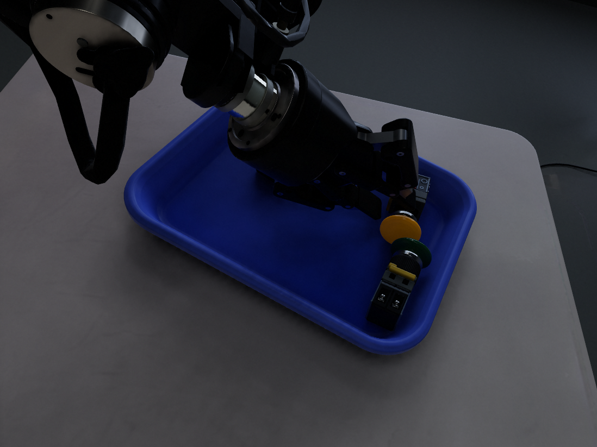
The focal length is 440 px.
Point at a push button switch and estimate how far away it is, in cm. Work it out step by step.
Pixel: (392, 302)
Opposite edges: (378, 325), (417, 240)
Apparent size = sqrt((417 - 378)**2 + (325 - 240)**2) = 94 px
Real size ~ 8.2 cm
Depth = focal length * real size / apparent size = 440 * 8.2 / 94 = 38.4 cm
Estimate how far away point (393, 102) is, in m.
1.79
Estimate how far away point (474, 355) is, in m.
0.38
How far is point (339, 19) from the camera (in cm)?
204.9
